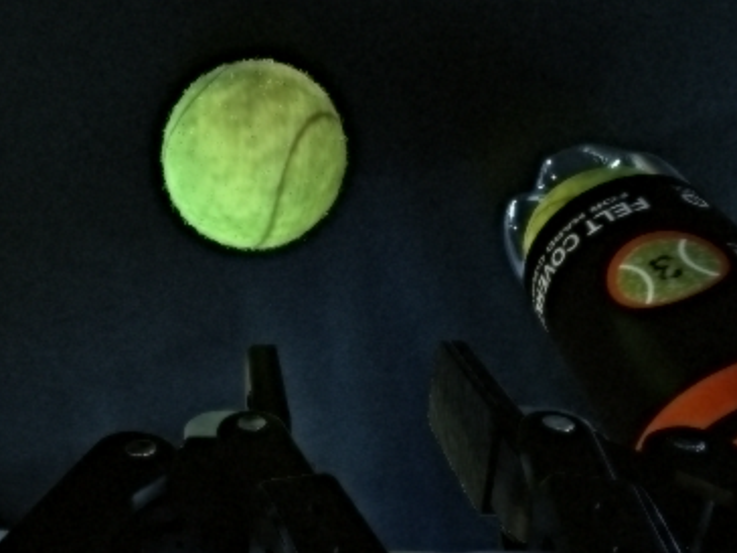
Euclidean the green ball located at x=278, y=152–pixel x=167, y=337	14.9 cm
the green ball located at x=278, y=152 distance from lens	25.0 cm
farther object (pixel x=731, y=31 | pixel x=703, y=365)	pixel x=731, y=31
range to pixel x=711, y=495	12.3 cm
